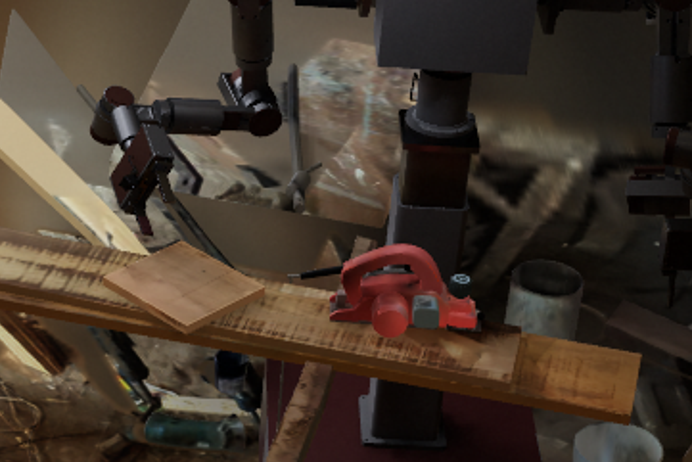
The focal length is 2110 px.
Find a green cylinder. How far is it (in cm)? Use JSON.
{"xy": [169, 426], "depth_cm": 487.2}
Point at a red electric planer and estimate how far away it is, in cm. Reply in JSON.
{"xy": [392, 300], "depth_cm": 374.0}
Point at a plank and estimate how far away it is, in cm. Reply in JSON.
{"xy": [581, 393], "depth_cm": 368.7}
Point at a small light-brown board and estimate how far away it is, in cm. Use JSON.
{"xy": [192, 282], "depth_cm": 385.6}
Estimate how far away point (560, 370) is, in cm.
374.6
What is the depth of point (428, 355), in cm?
372.9
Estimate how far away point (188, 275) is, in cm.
387.8
